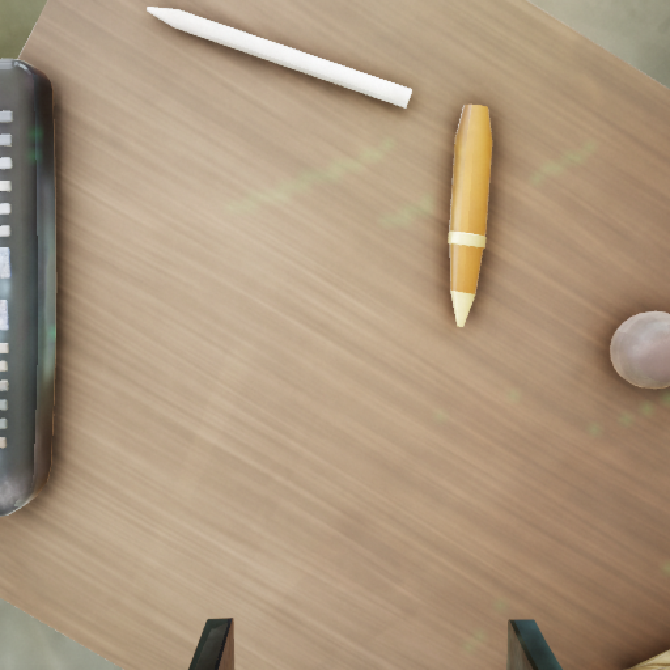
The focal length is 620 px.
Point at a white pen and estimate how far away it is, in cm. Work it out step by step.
Position in the image: (229, 37)
Edges: (147, 7), (409, 99)
Size in the image = √((409 - 147)² + (99 - 7)²) = 278 px
Real size ≈ 12.8 cm
Distance from the camera = focal length · real size / size in the image = 620 · 12.8 / 278 = 28.5 cm
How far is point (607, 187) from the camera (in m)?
0.294
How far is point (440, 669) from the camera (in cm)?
32.6
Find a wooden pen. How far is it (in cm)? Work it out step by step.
Position in the image: (478, 172)
Edges: (460, 326), (476, 104)
Size in the image = √((476 - 460)² + (326 - 104)²) = 223 px
Real size ≈ 10.2 cm
Distance from the camera = focal length · real size / size in the image = 620 · 10.2 / 223 = 28.4 cm
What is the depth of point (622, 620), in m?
0.319
